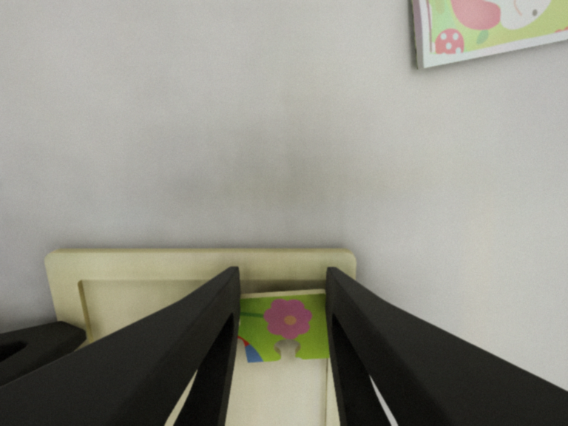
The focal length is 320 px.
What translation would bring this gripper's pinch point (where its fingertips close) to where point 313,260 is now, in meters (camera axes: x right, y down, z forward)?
(0.010, -0.006, 0.006)

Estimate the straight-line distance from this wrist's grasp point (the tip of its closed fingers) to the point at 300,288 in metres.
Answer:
0.014

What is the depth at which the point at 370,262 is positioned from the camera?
0.377 ft

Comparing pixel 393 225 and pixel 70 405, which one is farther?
pixel 393 225

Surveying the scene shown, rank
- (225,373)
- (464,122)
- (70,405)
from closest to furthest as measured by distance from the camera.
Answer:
(70,405)
(225,373)
(464,122)

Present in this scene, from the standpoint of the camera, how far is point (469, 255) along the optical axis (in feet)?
0.375

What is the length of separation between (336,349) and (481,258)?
0.067 metres

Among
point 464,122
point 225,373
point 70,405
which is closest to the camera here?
point 70,405

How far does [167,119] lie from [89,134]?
26 millimetres

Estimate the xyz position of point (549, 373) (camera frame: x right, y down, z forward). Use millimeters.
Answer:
(105, 64, 128)

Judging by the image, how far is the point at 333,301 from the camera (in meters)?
0.086

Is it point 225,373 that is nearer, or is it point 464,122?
point 225,373

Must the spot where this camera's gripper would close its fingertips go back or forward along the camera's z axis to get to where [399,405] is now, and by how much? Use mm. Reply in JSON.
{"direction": "back", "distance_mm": 59}

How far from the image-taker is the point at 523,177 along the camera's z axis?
0.351 feet

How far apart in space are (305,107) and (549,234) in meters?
0.096

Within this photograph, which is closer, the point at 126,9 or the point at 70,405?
the point at 70,405

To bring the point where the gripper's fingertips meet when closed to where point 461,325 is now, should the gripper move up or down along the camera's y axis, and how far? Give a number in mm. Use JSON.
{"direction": "down", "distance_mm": 20}

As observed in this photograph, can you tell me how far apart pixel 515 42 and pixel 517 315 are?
0.310 feet

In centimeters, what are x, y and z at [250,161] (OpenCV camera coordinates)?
(-1.1, -1.7, 10.5)

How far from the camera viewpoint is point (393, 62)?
0.320 feet

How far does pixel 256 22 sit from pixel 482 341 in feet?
0.454

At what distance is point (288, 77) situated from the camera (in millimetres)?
99

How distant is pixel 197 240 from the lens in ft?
0.370

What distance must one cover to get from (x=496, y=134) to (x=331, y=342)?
0.083 m

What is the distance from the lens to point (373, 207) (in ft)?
0.360

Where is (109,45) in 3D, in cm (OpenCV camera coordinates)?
(-5.2, -5.0, 9.6)

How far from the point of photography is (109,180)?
0.107 meters
